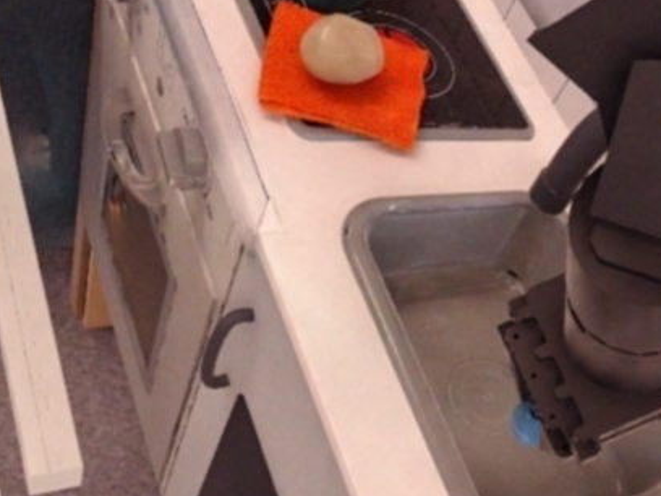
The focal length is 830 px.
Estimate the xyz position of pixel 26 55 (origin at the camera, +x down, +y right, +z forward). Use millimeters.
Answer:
(-192, -296, 968)

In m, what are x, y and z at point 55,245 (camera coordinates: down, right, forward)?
(0.002, -0.349, 1.220)

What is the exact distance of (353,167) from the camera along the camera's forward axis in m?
0.550

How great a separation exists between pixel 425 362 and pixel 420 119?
0.173m

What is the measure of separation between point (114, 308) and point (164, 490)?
0.640 ft

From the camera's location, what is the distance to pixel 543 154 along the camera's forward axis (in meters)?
0.620

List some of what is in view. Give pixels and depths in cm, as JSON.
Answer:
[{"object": "toy oven door", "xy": [166, 355], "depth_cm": 74.0}, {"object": "toy potato", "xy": [355, 42], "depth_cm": 56.1}, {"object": "oven knob", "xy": [193, 172], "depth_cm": 58.4}]

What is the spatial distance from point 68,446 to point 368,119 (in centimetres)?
28.6

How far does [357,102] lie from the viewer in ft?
1.893

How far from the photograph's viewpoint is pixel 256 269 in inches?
20.74

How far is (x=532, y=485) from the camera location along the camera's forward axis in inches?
19.86

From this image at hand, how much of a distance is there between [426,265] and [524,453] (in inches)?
6.00

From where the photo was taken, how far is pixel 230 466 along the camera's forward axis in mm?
612

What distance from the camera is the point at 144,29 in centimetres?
69.4

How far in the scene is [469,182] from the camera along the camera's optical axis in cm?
57.5
